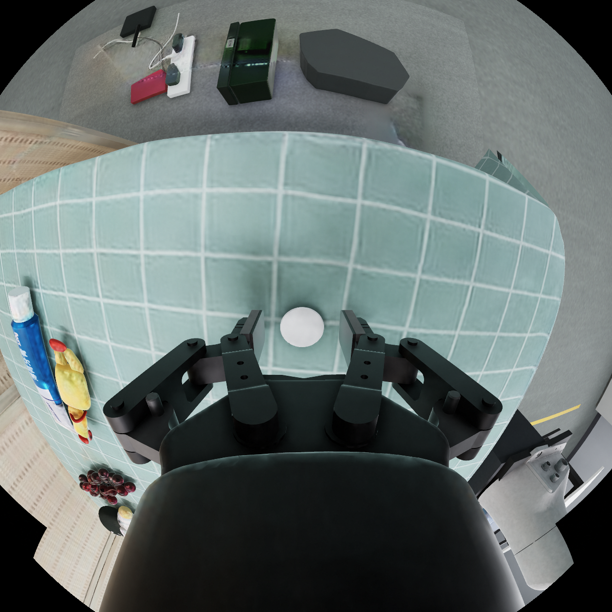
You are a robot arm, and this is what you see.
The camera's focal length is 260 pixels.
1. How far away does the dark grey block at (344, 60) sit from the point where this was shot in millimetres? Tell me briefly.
The range from the camera to the dark grey block at (344, 60) is 543 mm.
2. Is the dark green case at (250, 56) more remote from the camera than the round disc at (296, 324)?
yep
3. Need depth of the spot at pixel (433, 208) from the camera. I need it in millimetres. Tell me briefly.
The spot at pixel (433, 208) lies at roughly 145 mm from the camera.
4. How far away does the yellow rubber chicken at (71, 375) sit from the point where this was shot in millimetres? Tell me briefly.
The range from the camera to the yellow rubber chicken at (71, 375) is 161 mm.
